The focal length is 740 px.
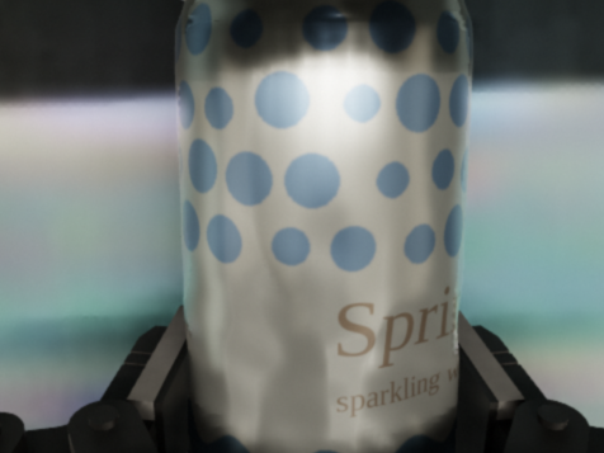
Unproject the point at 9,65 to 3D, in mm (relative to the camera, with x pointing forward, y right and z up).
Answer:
(182, -73, 40)

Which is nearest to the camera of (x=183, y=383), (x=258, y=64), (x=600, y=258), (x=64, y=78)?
(x=258, y=64)

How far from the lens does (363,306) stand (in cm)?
11.8

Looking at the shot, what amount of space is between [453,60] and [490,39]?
74 millimetres

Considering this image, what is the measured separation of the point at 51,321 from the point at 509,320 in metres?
0.13

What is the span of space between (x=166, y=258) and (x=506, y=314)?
95 mm

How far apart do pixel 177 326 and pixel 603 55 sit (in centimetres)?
12.5

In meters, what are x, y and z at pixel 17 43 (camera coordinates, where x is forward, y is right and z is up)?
(0.180, -0.070, 0.045)

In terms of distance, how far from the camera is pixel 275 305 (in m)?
0.12

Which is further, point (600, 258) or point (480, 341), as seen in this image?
point (600, 258)

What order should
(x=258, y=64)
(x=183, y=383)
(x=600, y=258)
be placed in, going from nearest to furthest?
(x=258, y=64)
(x=183, y=383)
(x=600, y=258)

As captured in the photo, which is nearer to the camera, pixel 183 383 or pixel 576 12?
pixel 183 383

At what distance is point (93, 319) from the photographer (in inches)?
8.03

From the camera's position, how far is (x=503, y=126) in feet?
0.63

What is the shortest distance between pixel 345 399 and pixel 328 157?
4.0 cm

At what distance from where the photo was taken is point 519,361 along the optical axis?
21.4cm

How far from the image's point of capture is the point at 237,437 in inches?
5.05

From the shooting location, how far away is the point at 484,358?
146 millimetres

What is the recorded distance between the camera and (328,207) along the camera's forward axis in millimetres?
114

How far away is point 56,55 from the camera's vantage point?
182 millimetres

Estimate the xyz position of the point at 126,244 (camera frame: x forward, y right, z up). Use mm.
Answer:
(198, -47, -5)

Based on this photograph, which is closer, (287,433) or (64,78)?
(287,433)
